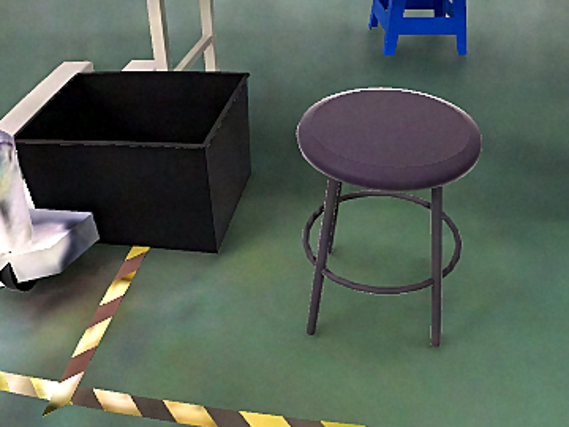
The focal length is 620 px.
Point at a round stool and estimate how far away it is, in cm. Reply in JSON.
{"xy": [361, 149], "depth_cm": 108.7}
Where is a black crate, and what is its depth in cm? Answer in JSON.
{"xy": [177, 162], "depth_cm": 137.5}
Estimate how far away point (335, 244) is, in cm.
161.1
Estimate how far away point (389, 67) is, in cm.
246.9
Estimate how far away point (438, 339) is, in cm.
134.3
